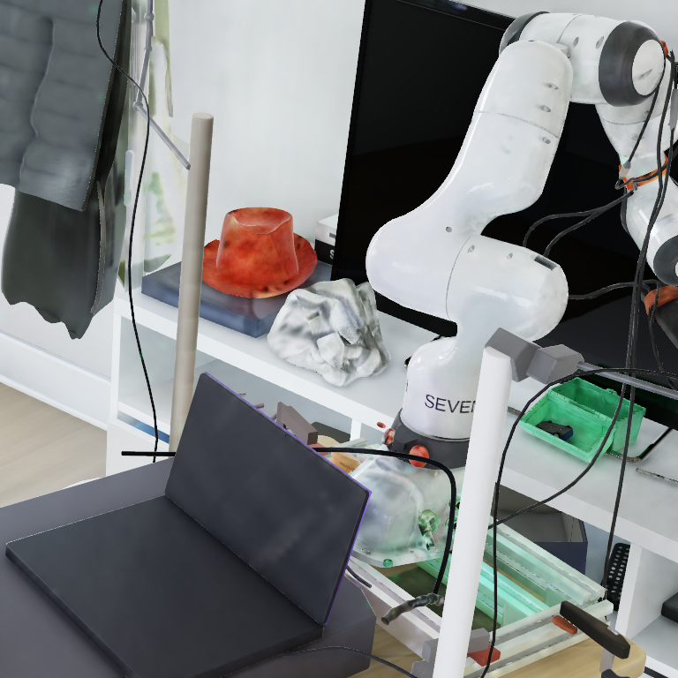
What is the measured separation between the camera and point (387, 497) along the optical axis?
2.141 metres

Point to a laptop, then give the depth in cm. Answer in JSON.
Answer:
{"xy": [200, 613], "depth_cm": 194.4}

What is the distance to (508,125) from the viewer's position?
2.074 m

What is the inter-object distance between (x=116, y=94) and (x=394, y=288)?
1250 millimetres

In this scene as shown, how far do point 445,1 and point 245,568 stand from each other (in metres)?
1.236

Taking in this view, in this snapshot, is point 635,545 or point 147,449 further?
point 147,449

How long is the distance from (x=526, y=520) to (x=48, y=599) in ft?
3.976

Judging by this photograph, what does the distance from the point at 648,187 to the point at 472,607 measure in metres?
0.856

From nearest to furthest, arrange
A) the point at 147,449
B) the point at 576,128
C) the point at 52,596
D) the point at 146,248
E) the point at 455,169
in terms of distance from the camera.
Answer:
the point at 52,596, the point at 455,169, the point at 576,128, the point at 147,449, the point at 146,248

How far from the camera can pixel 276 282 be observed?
3.228m

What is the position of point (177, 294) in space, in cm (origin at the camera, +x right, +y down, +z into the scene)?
(-29.6, -8.1, 318.0)

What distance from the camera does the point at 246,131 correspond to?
11.578 feet

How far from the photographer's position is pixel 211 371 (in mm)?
3444

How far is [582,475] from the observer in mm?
2143

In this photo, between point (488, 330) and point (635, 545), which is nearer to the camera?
point (488, 330)

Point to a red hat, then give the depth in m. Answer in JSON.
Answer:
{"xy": [252, 268], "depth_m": 3.207}

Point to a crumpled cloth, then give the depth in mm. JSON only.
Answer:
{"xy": [352, 346], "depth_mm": 2967}

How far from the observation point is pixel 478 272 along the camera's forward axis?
6.745 feet

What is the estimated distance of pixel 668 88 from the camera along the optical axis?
2137 mm

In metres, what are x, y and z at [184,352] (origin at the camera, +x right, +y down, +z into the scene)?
(-0.204, 0.018, 2.307)
